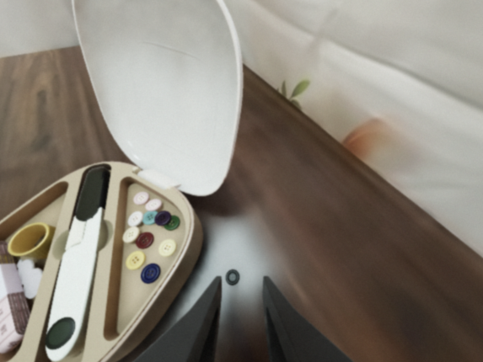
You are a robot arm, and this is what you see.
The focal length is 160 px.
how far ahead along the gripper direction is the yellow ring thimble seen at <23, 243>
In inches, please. About 0.5 inches.
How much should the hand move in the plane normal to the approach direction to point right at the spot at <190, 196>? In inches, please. 2.1 inches left; 1.2 inches up.
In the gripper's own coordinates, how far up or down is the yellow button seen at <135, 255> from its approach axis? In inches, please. 0.5 inches up.
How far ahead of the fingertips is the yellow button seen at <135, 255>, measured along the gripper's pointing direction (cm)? About 1.2 centimeters.
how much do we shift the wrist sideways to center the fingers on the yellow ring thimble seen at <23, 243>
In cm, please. 13.5 centimeters left.
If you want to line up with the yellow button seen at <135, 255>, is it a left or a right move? Left.
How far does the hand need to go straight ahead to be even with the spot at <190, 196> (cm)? About 8.2 centimeters.
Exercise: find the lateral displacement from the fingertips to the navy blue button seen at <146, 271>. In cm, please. 5.8 centimeters left.
